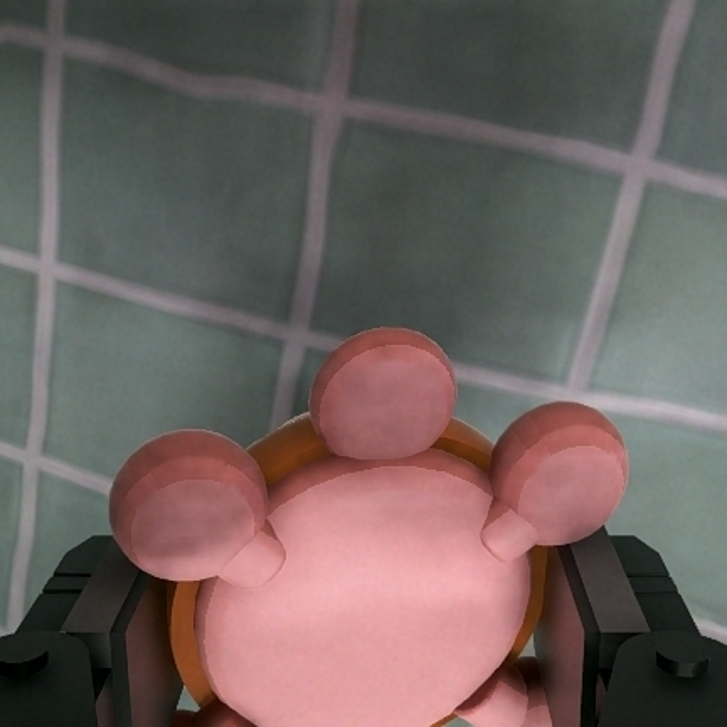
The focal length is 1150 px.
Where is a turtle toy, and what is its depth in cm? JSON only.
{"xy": [401, 611], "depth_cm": 12.9}
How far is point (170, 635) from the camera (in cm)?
13.3
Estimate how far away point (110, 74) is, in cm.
18.4
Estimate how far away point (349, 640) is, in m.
0.129
